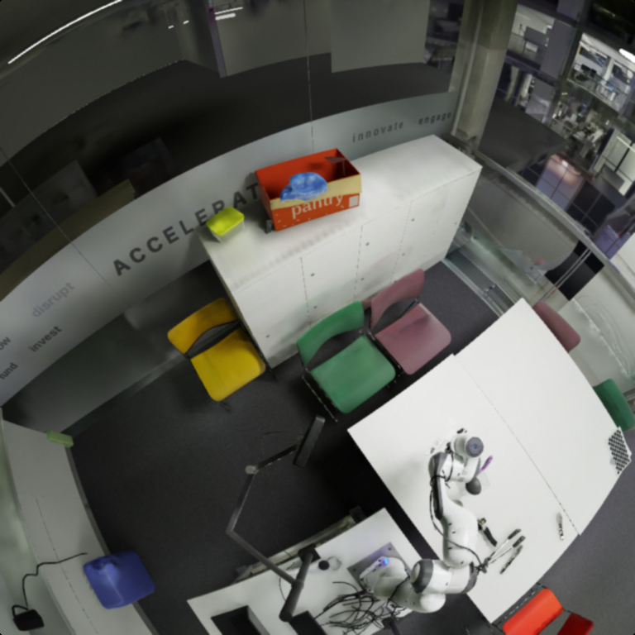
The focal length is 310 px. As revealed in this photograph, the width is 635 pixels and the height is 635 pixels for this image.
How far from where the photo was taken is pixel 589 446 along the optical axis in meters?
1.311

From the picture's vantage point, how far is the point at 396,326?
6.923 ft

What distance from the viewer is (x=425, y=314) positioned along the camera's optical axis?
2.115m

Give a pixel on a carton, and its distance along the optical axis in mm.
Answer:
(330,189), 1464 mm

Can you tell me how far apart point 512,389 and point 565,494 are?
2.604ft

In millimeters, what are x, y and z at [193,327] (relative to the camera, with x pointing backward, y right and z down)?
(-1814, -768, 59)

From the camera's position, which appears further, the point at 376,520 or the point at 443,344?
the point at 443,344

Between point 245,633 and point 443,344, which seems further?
point 443,344

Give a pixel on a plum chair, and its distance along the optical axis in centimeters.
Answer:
[414, 328], 208.2 centimeters

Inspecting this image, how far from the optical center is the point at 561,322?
1.722 meters

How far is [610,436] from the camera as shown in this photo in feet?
4.267

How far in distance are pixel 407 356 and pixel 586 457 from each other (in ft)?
4.752

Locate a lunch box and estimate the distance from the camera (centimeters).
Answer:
(231, 227), 151.5 centimeters

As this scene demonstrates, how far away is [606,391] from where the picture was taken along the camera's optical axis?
1514mm

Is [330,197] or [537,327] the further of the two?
[537,327]

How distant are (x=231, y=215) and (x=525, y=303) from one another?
1.978m

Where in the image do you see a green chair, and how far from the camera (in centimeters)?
(342, 383), 192.0 centimeters

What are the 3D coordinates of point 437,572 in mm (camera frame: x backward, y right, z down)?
(-628, 347, 736)

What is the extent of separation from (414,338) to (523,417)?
909mm

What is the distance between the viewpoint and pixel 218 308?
1.823 m

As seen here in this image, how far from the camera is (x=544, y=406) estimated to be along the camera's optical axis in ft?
4.841
